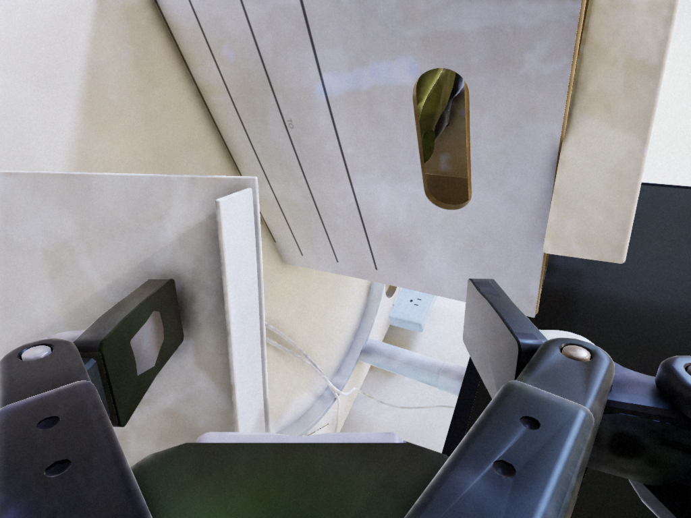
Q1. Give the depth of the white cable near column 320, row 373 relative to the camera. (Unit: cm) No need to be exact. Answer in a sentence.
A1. The depth of the white cable near column 320, row 373 is 50 centimetres.

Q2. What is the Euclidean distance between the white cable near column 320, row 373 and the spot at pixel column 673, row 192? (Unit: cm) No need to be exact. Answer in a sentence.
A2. A string stretched from the white cable near column 320, row 373 to the spot at pixel column 673, row 192 would measure 53 centimetres.

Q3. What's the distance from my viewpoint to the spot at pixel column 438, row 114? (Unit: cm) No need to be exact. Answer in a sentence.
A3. The estimated depth of the spot at pixel column 438, row 114 from the camera is 34 centimetres.

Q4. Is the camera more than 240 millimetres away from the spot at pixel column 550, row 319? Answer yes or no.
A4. Yes

